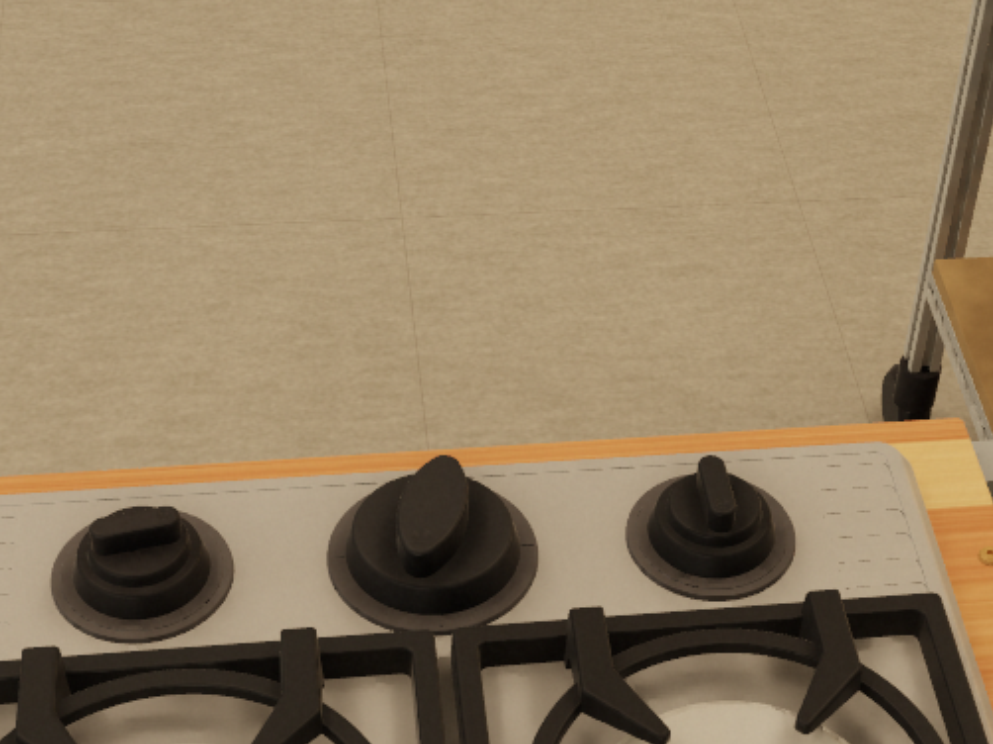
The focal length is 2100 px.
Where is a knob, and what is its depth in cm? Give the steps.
Location: (161, 564)
Edge pixels: (73, 562), (211, 562)
Apparent size = 211 - 73 = 138 px
True size ≈ 3.6 cm
Depth = focal length * true size / apparent size = 2100 * 3.6 / 138 = 54.8 cm
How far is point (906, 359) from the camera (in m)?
1.370
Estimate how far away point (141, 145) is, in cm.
159.0
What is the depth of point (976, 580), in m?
0.612
